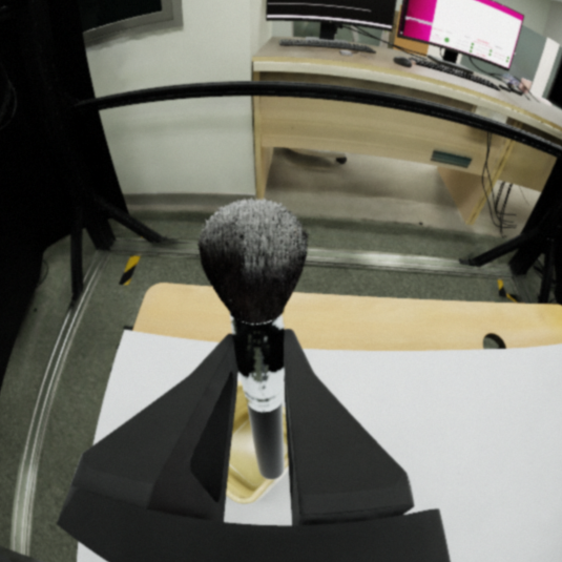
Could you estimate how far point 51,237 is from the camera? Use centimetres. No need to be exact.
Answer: About 116 cm
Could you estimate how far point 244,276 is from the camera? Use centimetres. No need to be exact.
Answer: About 8 cm
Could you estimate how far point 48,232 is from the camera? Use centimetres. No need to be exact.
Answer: About 112 cm
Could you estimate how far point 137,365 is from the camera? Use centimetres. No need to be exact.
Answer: About 34 cm
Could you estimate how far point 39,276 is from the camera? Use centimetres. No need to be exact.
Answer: About 115 cm
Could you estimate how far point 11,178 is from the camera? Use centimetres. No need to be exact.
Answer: About 78 cm
